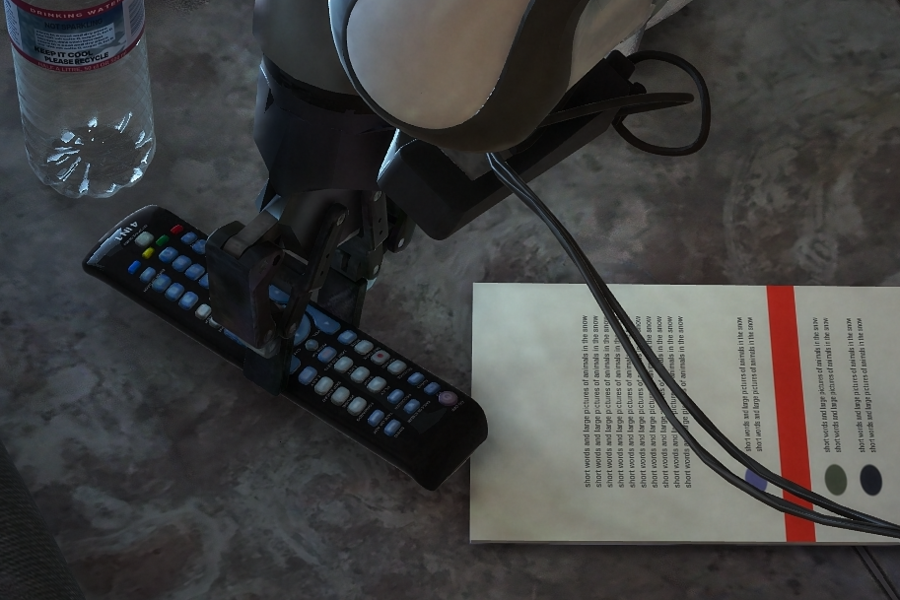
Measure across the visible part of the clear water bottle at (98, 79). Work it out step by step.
True size ≈ 6.3 cm
Endpoints: (16, 87), (149, 75)
Size in pixels = √((149 - 16)² + (87 - 75)²) = 134 px
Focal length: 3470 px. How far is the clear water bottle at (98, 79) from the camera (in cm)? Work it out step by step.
Depth = focal length × true size / size in pixels = 3470 × 6.3 / 134 = 163.1 cm
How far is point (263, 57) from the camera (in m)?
1.474
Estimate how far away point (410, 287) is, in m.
1.659
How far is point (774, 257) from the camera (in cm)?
167.8
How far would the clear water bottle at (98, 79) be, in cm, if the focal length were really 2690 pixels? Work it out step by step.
Depth = focal length × true size / size in pixels = 2690 × 6.3 / 134 = 126.5 cm
